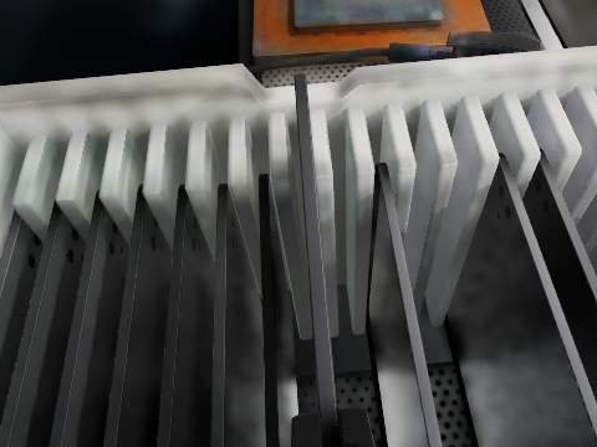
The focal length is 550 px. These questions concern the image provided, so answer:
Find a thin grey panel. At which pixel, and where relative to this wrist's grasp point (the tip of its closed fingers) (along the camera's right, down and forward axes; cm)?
(325, 337), offset (-0.1, -2.3, 1.0)

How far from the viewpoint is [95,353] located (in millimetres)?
277

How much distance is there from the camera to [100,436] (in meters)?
0.27

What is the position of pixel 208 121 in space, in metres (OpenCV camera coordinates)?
(-0.052, -0.059, 0.318)

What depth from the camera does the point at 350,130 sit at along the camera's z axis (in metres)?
0.31

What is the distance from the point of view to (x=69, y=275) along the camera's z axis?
30.8cm

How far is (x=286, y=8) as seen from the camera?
725 mm

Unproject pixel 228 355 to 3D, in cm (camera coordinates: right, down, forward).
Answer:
(-3.3, 6.2, 25.8)

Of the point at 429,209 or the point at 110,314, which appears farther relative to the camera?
the point at 429,209

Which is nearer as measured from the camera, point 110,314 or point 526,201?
point 110,314

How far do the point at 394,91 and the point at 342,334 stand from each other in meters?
0.23

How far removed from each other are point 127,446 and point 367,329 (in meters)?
0.26

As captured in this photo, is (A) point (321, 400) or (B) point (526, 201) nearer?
(A) point (321, 400)

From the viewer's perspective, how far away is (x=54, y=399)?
0.914 feet

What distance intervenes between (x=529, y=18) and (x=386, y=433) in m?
0.58

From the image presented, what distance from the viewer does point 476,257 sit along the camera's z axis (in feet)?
1.22

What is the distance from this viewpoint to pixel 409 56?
1.991 ft

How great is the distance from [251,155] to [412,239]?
0.452ft
